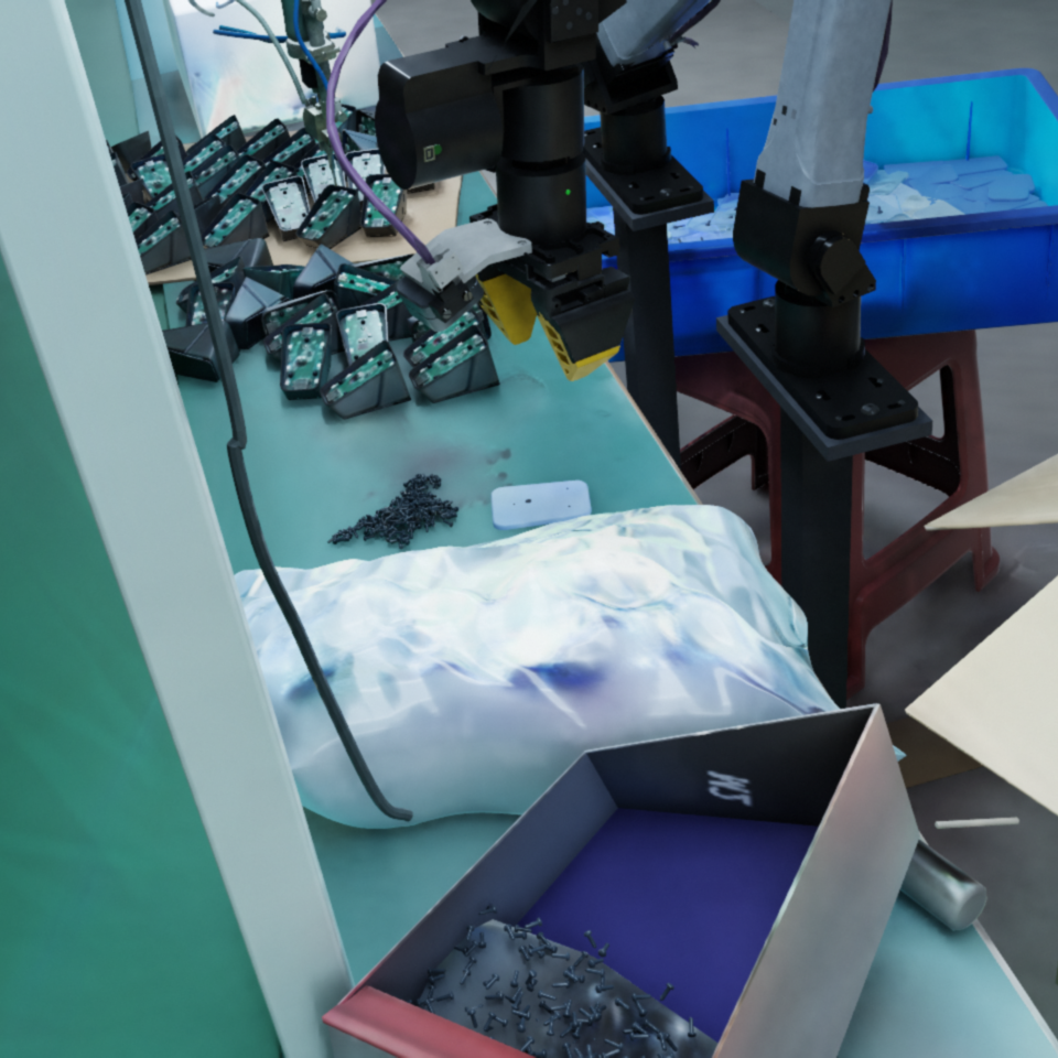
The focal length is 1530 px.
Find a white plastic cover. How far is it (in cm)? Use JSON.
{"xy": [537, 506], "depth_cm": 109.3}
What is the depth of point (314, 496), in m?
1.150
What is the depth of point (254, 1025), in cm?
78.3
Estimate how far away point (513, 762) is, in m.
0.818
